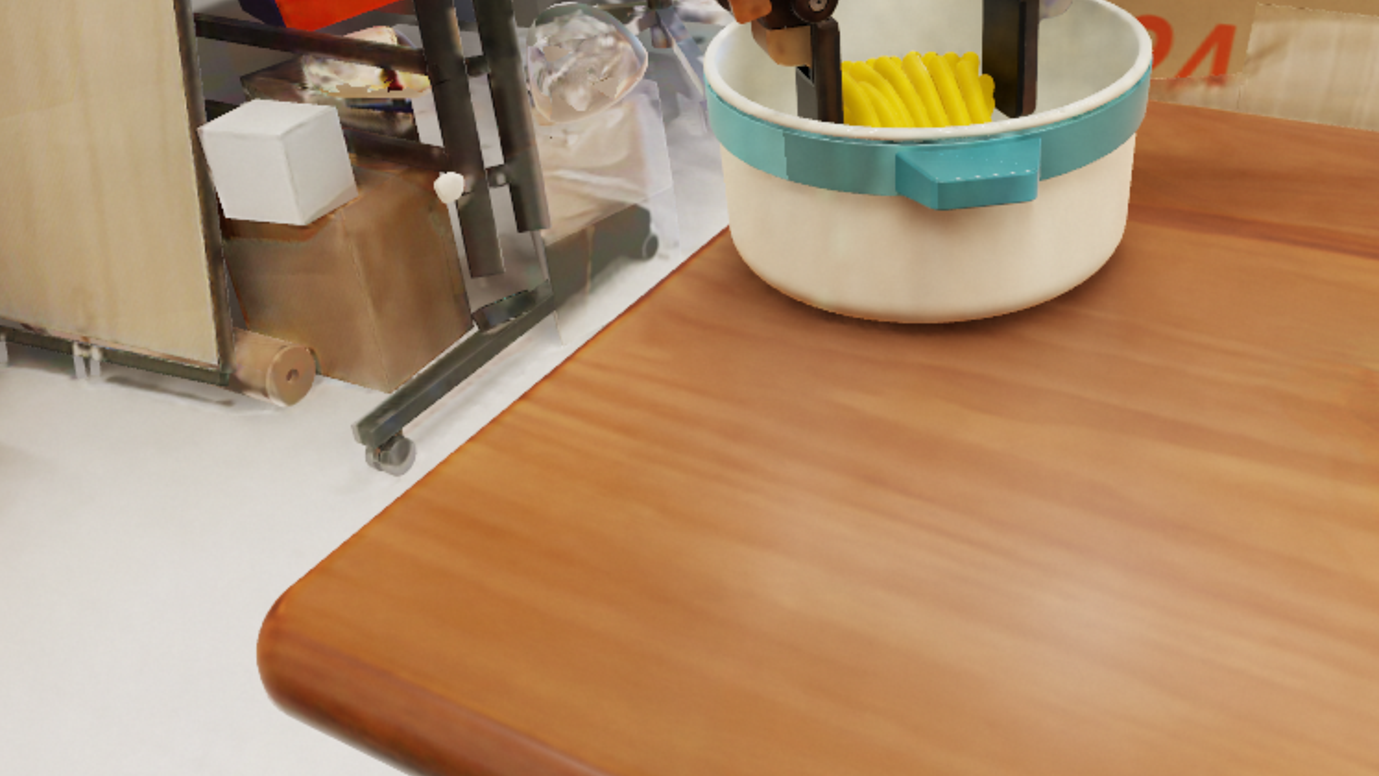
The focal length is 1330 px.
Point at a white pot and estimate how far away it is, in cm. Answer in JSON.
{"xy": [1003, 248], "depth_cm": 34.5}
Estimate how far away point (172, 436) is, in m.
1.684
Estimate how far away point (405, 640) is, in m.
0.275
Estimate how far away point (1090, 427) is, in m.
0.319
